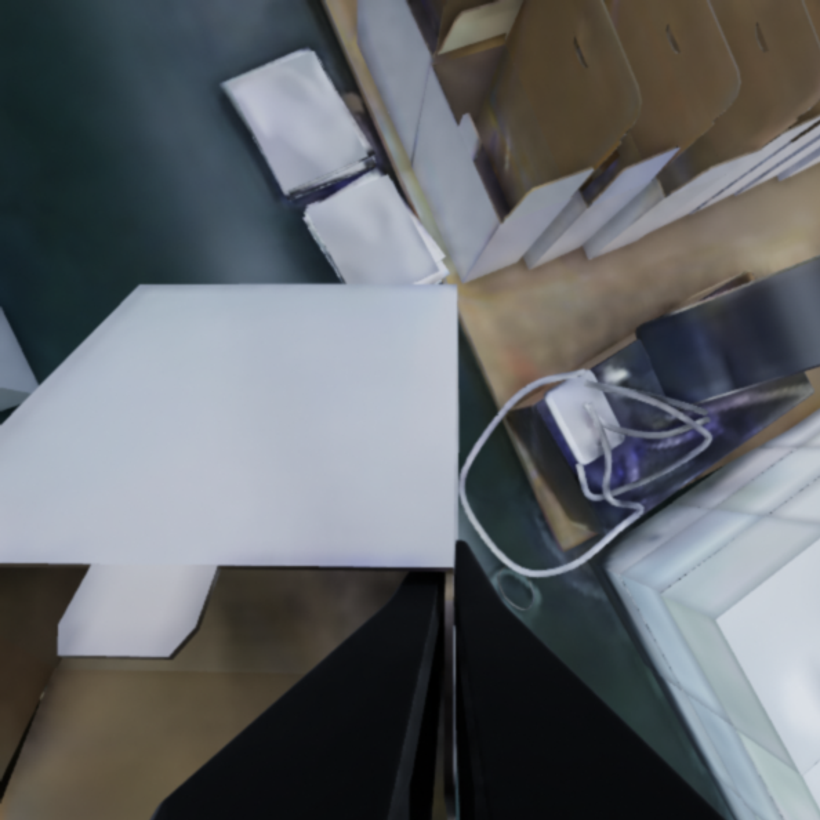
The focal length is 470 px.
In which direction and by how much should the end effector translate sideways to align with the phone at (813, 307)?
right by 241 millimetres

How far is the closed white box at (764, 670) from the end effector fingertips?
about 271 millimetres

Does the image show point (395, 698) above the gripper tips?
no

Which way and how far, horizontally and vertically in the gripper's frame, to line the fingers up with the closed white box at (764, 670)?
right by 185 millimetres, then down by 169 millimetres

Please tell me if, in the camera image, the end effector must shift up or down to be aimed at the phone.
up

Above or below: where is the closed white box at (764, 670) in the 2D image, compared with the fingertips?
below

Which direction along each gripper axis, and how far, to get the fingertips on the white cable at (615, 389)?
right by 110 millimetres, then down by 38 millimetres, then forward by 215 millimetres

